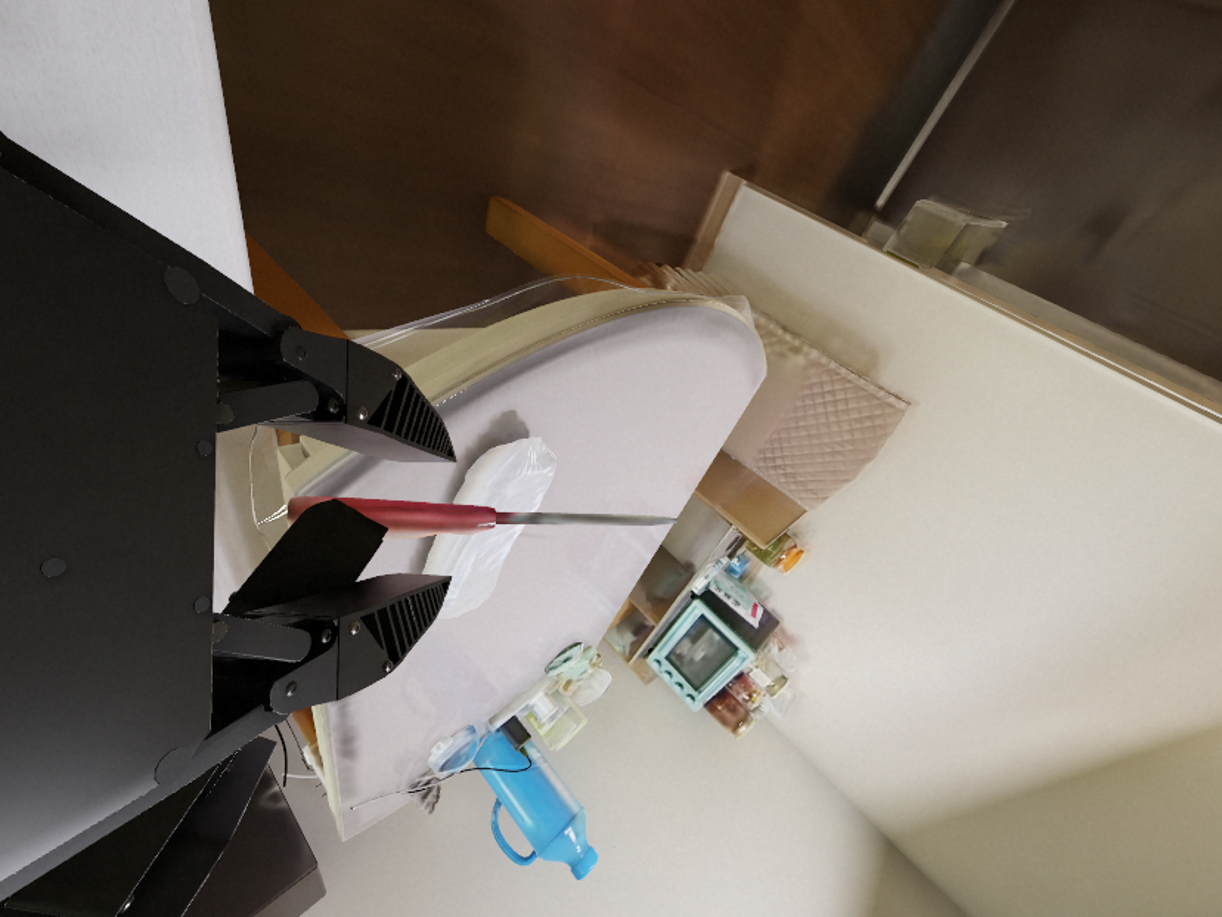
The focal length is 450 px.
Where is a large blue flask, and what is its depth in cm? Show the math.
Position in the image: (536, 799)
Opposite edges: (497, 843), (576, 798)
Apparent size = sqrt((576 - 497)^2 + (843 - 798)^2) = 91 px
True size: about 20.0 cm
Distance from the camera = focal length * true size / apparent size = 450 * 20.0 / 91 = 98.9 cm
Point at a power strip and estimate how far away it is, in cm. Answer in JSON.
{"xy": [540, 703], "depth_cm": 104.1}
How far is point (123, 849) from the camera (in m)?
0.125
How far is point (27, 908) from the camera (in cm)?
11.4
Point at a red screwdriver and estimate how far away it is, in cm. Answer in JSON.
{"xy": [473, 519], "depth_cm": 19.8}
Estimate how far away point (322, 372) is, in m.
0.110
